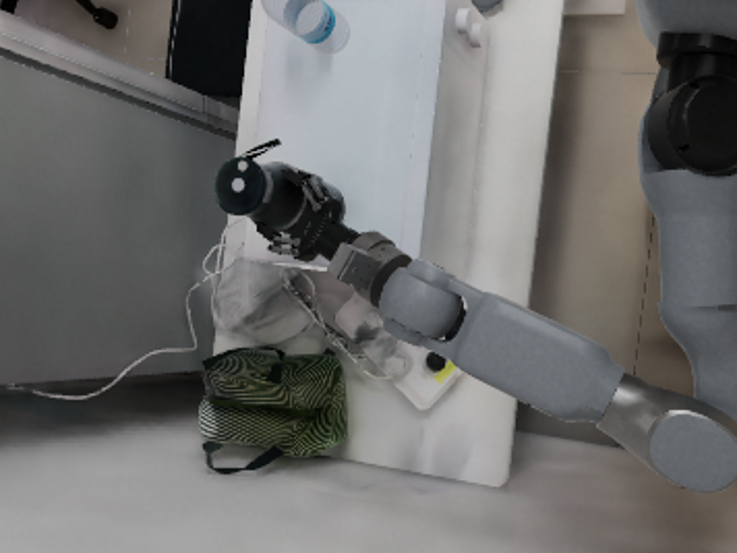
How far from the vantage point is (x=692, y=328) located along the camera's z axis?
0.965 metres

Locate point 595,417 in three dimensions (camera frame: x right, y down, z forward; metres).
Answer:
(0.254, 0.157, 1.013)

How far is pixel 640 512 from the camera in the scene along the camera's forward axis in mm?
1536

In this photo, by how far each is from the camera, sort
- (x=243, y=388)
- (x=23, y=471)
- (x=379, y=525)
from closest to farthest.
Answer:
(x=379, y=525) → (x=23, y=471) → (x=243, y=388)

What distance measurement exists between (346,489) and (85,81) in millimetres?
808

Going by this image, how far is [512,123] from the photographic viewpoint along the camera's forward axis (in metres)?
1.614

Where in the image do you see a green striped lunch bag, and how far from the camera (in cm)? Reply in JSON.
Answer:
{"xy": [297, 413], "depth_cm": 156.4}

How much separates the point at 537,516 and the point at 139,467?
637mm

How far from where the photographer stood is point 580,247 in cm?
228.3

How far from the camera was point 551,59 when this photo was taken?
159.4 cm

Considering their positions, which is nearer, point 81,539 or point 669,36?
point 669,36

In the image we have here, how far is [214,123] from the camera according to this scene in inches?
76.28

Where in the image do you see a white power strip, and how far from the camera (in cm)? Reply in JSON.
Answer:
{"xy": [421, 386], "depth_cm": 161.0}

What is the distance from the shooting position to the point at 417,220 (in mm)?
1391

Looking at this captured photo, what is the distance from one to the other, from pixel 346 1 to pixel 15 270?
65.1 centimetres

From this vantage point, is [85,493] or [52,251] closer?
[85,493]

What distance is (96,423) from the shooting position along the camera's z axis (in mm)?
1800

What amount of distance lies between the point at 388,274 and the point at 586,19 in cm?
145.6

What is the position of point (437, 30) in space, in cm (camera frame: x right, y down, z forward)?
(10.6, -36.9, 139.6)

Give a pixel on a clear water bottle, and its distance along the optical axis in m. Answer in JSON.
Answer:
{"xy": [295, 17], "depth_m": 1.305}
